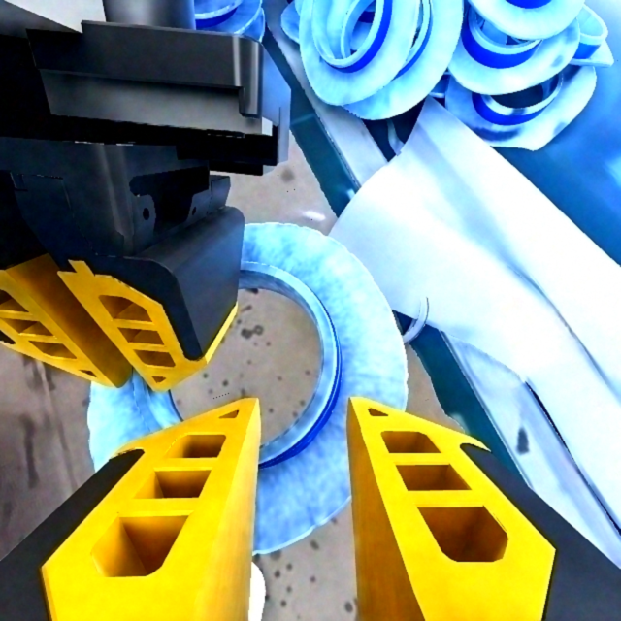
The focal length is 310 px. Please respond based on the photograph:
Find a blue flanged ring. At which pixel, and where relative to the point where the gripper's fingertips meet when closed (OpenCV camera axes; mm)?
(377,69), offset (65, -255, 190)

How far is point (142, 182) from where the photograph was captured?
0.233 ft

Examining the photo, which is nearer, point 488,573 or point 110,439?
point 488,573

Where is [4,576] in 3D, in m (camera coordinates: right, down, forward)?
(-0.036, 0.032, 0.036)

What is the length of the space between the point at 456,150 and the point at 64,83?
13.34 inches

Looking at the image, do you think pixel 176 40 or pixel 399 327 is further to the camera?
pixel 399 327

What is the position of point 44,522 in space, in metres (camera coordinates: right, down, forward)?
(-0.039, 0.031, 0.044)

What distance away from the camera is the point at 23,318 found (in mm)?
81

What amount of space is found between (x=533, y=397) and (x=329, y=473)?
23.0 centimetres

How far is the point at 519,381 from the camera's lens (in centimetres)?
25.9

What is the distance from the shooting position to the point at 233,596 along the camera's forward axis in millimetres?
53

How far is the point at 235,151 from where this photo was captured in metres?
0.073

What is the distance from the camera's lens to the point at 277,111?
0.064 meters

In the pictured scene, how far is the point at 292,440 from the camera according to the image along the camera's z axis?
102mm

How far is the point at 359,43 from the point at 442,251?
0.238 meters

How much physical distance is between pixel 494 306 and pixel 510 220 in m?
0.085

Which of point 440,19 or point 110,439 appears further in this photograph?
point 440,19

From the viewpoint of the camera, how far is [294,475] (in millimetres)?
113
